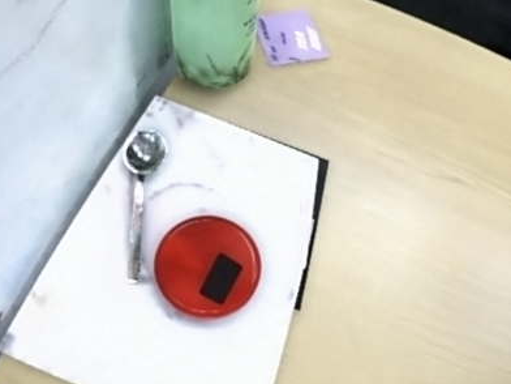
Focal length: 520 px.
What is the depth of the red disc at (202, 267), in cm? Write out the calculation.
Physical span ~ 9.1 cm
Opposite edges: (153, 267), (262, 267)
Apparent span = 262 - 153 = 109 px
Distance from the camera = focal length * physical span / apparent span = 520 * 9.1 / 109 = 43.4 cm
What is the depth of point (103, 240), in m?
0.454
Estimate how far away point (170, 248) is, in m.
0.434
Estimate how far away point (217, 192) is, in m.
0.484
